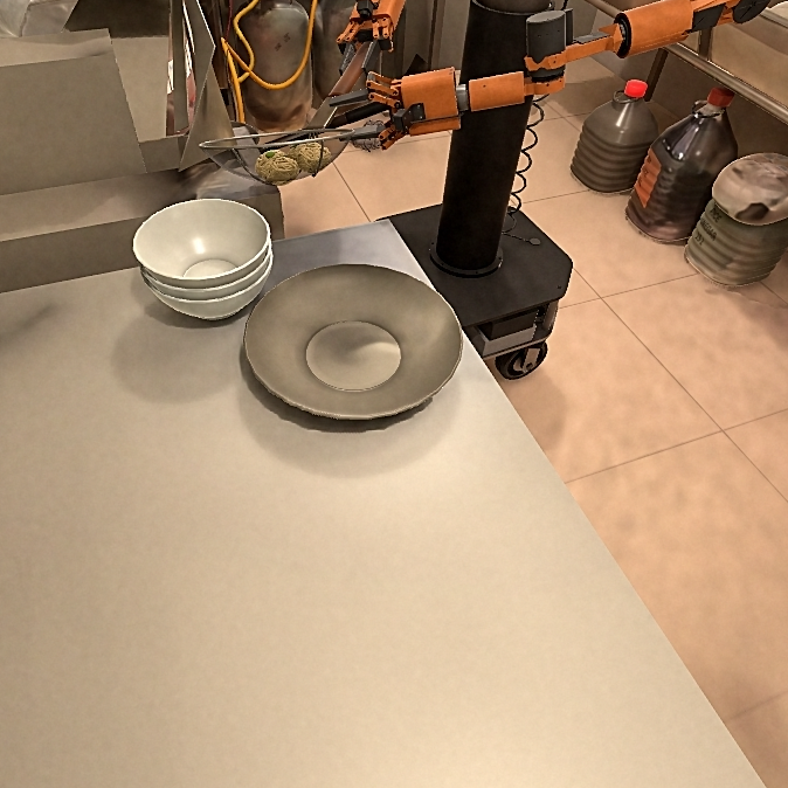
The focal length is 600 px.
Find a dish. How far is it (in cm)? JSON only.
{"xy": [340, 327], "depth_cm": 79.9}
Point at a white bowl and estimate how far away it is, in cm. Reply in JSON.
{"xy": [192, 253], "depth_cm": 82.0}
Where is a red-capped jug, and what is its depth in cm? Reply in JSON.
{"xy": [614, 136], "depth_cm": 231.3}
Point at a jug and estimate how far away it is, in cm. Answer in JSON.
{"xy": [738, 255], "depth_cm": 201.7}
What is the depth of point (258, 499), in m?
0.64
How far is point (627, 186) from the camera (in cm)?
247.5
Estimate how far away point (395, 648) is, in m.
0.54
